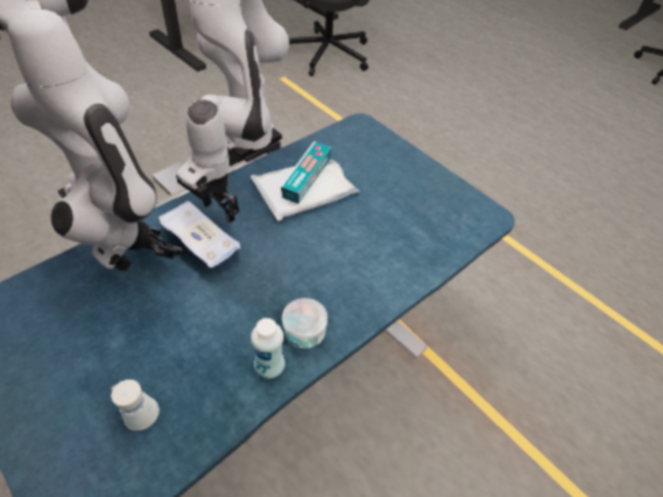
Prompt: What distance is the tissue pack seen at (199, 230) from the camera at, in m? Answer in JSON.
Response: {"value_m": 1.35}

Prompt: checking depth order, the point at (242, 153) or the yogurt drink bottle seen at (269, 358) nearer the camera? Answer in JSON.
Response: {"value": "yogurt drink bottle seen at (269, 358)"}

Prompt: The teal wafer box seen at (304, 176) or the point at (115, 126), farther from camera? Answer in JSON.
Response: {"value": "teal wafer box seen at (304, 176)"}

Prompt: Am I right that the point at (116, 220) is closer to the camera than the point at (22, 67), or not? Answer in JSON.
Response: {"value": false}

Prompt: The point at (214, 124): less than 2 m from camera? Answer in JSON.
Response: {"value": true}

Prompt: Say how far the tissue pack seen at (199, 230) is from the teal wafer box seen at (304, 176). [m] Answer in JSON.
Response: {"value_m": 0.33}

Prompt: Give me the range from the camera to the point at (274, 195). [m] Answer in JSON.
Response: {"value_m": 1.50}

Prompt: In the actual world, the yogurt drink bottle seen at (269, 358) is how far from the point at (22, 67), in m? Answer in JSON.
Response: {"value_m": 0.71}

